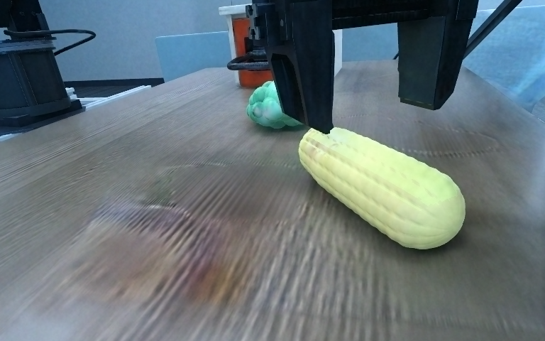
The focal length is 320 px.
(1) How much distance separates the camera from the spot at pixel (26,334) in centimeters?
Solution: Approximately 10.7 cm.
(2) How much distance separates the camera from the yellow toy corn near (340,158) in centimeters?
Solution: Approximately 14.5 cm.
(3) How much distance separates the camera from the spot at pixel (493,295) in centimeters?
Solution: Approximately 10.5 cm.
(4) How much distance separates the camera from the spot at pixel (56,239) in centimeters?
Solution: Approximately 15.5 cm.
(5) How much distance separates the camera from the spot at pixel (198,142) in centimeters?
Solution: Approximately 26.4 cm.
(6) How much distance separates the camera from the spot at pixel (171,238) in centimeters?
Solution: Approximately 14.8 cm.
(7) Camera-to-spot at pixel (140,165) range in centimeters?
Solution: Approximately 23.0 cm.
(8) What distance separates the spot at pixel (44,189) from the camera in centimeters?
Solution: Approximately 20.7 cm.
